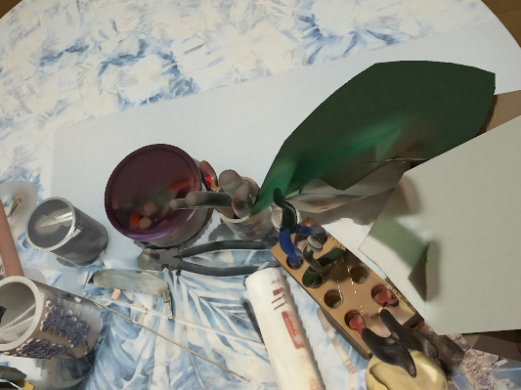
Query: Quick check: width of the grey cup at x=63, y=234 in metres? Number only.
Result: 0.076
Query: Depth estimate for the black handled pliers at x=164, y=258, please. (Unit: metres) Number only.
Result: 0.752
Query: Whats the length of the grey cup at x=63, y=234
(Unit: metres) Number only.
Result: 0.125
